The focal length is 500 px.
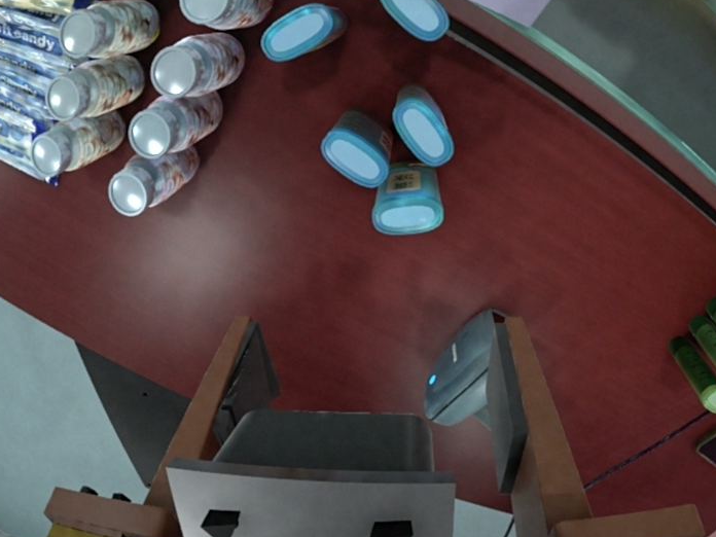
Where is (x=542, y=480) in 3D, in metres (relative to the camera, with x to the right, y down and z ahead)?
(0.033, 0.039, 0.082)

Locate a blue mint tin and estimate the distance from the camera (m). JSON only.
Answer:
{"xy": [290, 32], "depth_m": 0.236}

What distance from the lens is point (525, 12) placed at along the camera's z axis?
201 millimetres

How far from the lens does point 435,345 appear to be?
41.4 cm

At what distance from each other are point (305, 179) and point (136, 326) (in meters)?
0.221

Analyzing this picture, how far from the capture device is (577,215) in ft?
1.137

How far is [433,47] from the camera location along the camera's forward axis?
303 millimetres

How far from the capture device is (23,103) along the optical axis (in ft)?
1.052

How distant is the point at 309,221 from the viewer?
14.61 inches

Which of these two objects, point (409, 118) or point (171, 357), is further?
point (171, 357)

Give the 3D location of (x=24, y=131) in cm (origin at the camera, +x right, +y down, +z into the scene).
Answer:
(-27.0, -11.0, 33.2)

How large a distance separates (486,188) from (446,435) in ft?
0.825

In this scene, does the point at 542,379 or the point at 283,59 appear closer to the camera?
the point at 542,379

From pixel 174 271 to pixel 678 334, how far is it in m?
0.450

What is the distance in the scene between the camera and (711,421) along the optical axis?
43.6 cm

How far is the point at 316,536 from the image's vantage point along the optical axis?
0.042m

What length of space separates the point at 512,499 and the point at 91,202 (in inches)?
15.57

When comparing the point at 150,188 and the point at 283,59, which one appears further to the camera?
the point at 150,188
